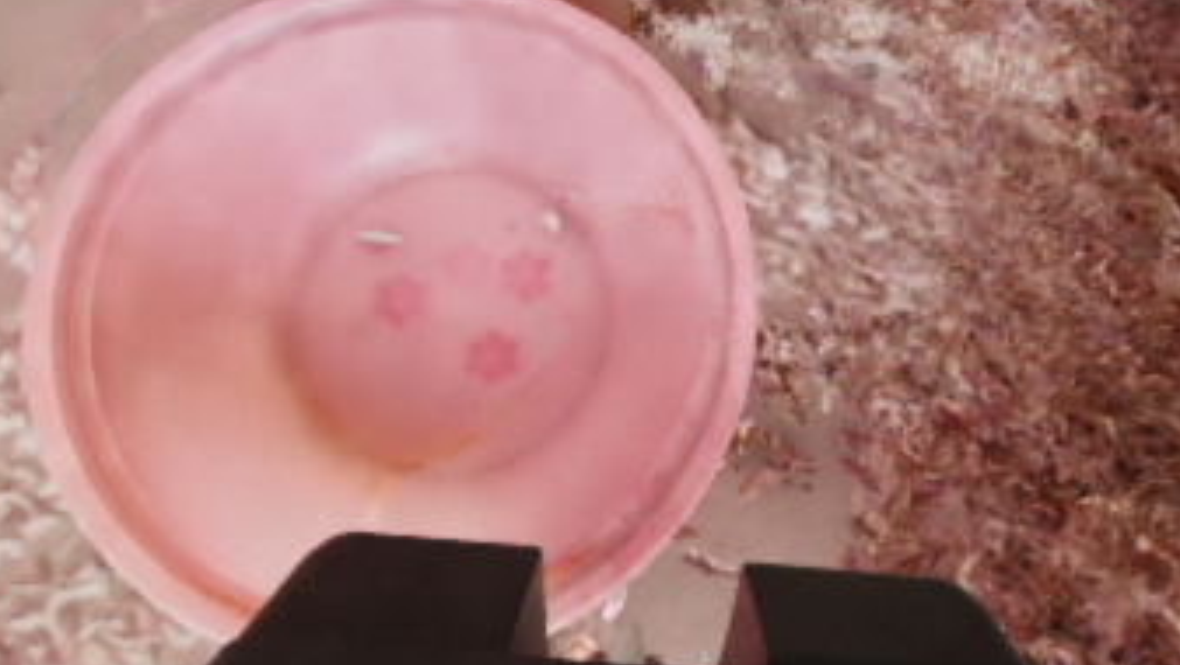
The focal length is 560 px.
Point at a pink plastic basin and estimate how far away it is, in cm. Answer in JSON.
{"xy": [618, 334], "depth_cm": 39.8}
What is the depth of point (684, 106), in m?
0.294
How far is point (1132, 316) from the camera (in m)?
0.383
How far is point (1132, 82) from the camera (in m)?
0.424
